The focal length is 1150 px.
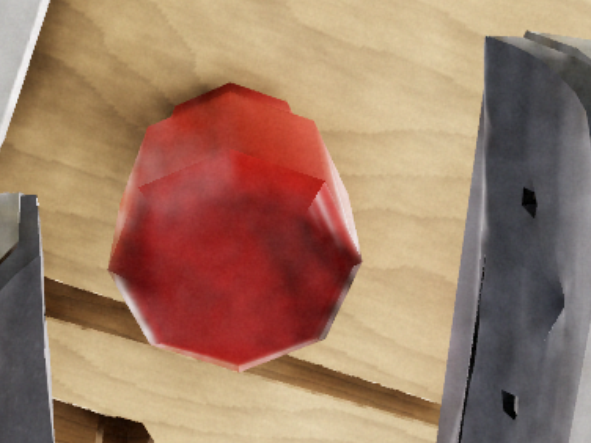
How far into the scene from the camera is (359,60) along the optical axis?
0.432 feet

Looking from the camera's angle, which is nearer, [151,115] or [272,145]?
[272,145]

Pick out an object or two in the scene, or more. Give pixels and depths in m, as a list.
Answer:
- knob (245, 269): 0.109 m

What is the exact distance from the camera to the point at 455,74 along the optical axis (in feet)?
0.437

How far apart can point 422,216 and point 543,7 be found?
29mm

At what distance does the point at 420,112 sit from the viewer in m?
0.135

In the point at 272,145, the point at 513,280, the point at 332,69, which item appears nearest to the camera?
the point at 513,280

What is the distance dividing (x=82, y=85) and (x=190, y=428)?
49 mm

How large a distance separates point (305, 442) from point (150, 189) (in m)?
0.059

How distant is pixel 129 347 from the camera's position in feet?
0.476

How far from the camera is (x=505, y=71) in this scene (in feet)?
0.279

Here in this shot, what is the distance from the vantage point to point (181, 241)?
107mm

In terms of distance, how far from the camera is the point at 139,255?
10.8cm

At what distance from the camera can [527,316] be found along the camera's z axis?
0.294 ft

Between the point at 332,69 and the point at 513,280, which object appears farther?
the point at 332,69

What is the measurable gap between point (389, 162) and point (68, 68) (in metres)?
0.039

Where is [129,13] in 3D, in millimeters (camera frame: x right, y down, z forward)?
(-19, -23, 127)

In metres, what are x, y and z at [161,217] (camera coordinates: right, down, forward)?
(-0.012, 0.000, 0.106)
